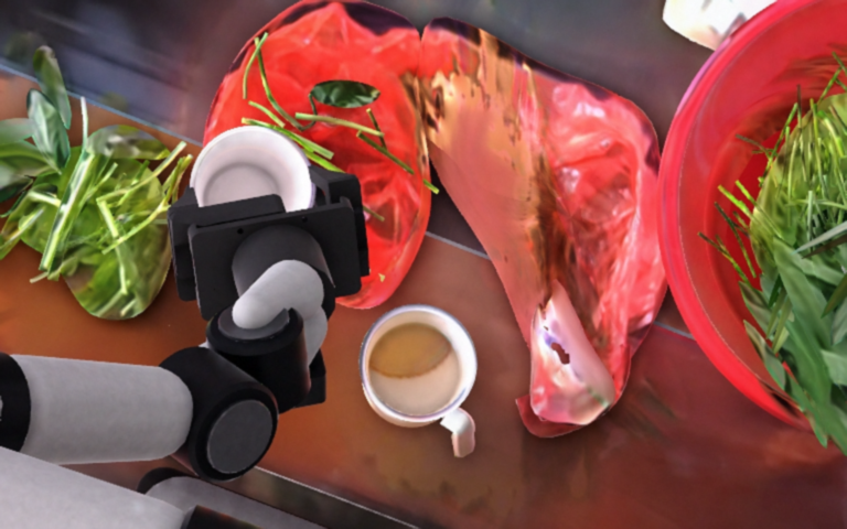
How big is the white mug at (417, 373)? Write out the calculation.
Real size ≈ 8.6 cm
Edge pixels: (416, 427), (419, 304)
Size in the image = sqrt((419 - 416)^2 + (427 - 304)^2) = 123 px
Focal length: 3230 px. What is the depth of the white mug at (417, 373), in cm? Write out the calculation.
Distance from the camera = focal length * real size / size in the image = 3230 * 8.6 / 123 = 225.8 cm
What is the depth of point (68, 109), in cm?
220.6
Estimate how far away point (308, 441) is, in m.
2.211
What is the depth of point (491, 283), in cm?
224.0
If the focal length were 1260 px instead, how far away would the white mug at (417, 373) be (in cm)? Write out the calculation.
Distance from the camera = focal length * real size / size in the image = 1260 * 8.6 / 123 = 88.1 cm
